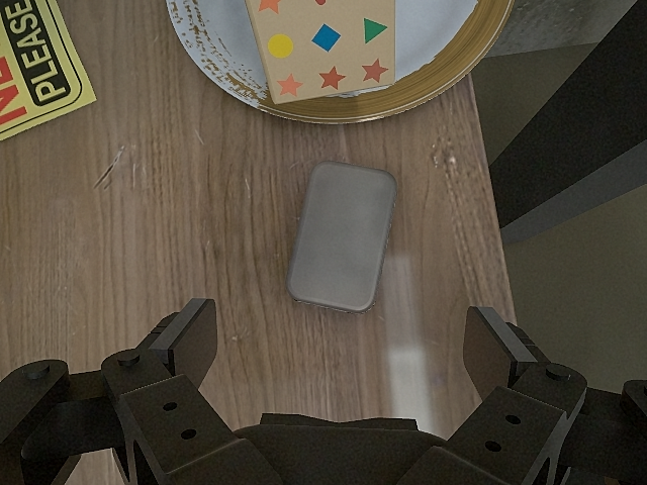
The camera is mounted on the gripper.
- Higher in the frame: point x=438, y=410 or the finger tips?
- the finger tips
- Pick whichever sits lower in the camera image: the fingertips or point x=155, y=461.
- point x=155, y=461
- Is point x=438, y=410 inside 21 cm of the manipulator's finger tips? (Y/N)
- Y
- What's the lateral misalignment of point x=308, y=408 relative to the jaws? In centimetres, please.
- left 1.9 cm
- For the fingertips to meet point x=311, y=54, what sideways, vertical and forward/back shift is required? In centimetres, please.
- left 1.3 cm / up 9.6 cm / forward 5.5 cm
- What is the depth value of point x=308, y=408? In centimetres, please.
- approx. 27.9 cm
